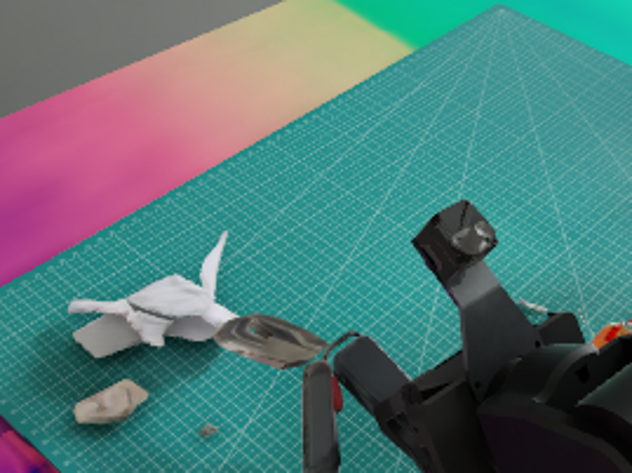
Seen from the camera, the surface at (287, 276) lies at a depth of 727 millimeters.
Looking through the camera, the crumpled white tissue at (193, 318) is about 683 millimeters away.
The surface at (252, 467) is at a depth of 620 millimeters.
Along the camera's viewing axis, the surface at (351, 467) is 622 millimeters out.
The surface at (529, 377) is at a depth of 452 millimeters.
